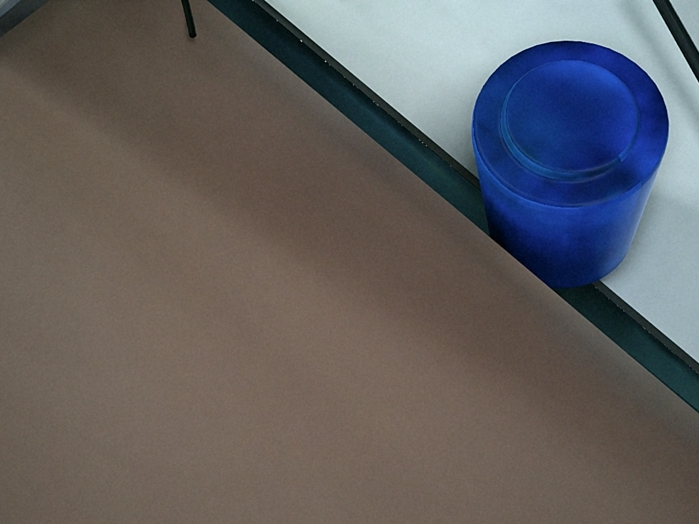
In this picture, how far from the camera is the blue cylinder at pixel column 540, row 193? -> 573 millimetres
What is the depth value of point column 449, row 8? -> 635 millimetres
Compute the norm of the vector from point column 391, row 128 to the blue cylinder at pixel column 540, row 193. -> 67 millimetres
